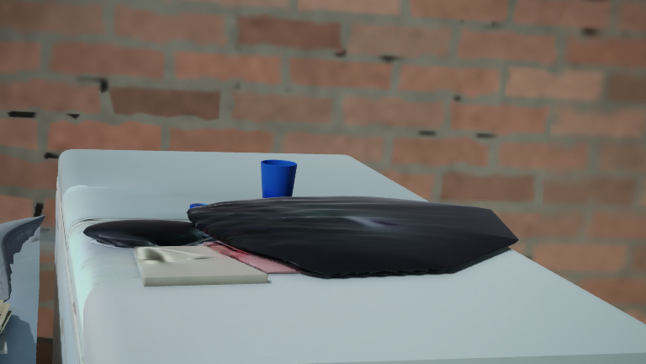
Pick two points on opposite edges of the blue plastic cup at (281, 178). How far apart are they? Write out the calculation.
Real span ~ 4.9 cm
Edges: (261, 178), (295, 178)
Span in pixels = 295 - 261 = 34 px
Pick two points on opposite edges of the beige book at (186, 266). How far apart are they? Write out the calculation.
Real span ~ 12.3 cm
Edges: (137, 266), (250, 266)
Span in pixels = 250 - 137 = 113 px
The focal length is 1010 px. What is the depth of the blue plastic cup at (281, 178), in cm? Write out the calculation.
Distance from the camera = focal length * real span / span in pixels = 1010 * 4.9 / 34 = 145.6 cm
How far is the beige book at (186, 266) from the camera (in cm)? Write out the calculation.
Distance from the camera = focal length * real span / span in pixels = 1010 * 12.3 / 113 = 109.9 cm
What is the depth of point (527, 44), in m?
2.226
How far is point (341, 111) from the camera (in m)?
2.174
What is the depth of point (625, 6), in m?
2.253
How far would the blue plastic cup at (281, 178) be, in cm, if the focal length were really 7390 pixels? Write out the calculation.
Distance from the camera = focal length * real span / span in pixels = 7390 * 4.9 / 34 = 1065.0 cm
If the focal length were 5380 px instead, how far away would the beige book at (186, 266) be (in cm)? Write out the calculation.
Distance from the camera = focal length * real span / span in pixels = 5380 * 12.3 / 113 = 585.6 cm
